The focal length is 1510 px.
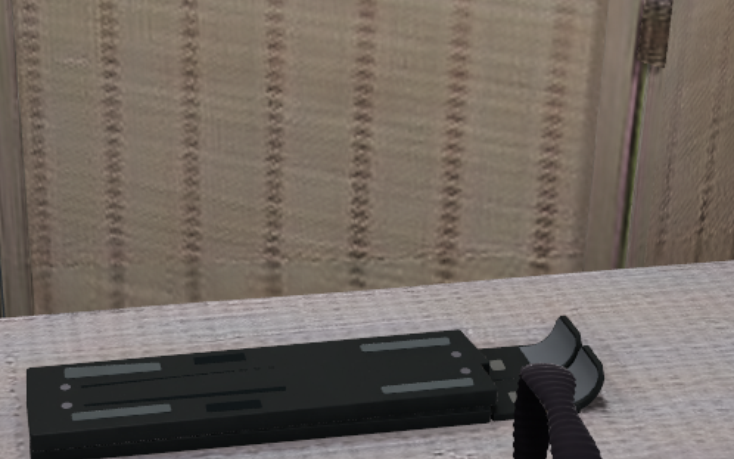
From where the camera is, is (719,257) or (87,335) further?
(719,257)

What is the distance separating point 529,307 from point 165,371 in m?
0.21

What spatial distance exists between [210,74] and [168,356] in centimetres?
36.1

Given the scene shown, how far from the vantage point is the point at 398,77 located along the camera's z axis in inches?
39.52

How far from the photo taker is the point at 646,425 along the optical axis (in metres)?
0.73

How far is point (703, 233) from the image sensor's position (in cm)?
109.2

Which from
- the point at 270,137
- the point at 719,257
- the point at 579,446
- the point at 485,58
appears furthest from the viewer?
the point at 719,257

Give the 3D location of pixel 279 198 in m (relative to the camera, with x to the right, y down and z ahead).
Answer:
(-0.062, -0.022, 1.074)

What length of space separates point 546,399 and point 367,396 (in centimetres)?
21.9

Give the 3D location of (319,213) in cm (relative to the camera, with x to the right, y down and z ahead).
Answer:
(-3.4, -1.1, 106.7)

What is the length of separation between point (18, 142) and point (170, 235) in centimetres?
13.7

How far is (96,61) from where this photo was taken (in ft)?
3.56

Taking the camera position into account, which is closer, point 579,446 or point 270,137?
point 579,446

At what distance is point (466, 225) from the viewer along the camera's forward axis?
1.03 metres

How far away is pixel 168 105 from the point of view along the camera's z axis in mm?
1078

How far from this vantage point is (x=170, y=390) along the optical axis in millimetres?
710

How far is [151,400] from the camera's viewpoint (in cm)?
70.2
